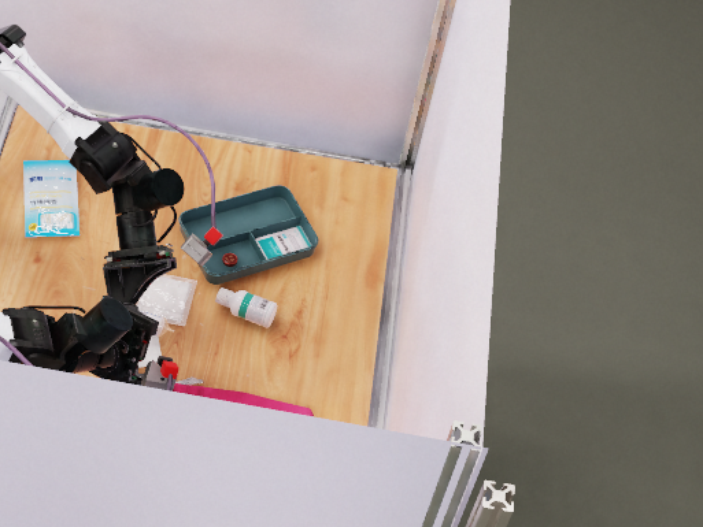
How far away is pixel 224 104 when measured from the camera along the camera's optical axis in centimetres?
289.1

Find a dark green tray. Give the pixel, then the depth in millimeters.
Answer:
[245,218], 2757 millimeters

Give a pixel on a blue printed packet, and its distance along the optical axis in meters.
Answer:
(50, 182), 2.735 meters

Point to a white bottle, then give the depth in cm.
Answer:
(237,307), 259.0 cm

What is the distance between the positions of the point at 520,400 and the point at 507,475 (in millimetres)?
206

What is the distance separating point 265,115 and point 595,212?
1289 mm

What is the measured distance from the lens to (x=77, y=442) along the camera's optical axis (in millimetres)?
1506

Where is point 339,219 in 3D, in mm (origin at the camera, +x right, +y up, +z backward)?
(-22, 79, -2786)

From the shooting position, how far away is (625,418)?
139.15 inches

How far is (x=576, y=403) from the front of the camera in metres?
3.542

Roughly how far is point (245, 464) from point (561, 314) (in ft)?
7.483

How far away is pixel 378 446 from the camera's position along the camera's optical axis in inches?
56.99

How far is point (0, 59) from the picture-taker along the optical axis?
2306 millimetres

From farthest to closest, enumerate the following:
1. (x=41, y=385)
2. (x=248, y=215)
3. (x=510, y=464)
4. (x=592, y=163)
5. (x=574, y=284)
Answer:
(x=592, y=163) → (x=574, y=284) → (x=510, y=464) → (x=248, y=215) → (x=41, y=385)

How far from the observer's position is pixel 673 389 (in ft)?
11.824

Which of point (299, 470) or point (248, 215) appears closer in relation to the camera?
point (299, 470)

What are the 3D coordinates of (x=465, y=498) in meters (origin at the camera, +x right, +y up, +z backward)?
(0.110, -0.229, -1.502)

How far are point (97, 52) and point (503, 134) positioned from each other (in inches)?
58.89

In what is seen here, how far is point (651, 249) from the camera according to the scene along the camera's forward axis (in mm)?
3866

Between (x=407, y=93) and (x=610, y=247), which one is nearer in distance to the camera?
(x=407, y=93)
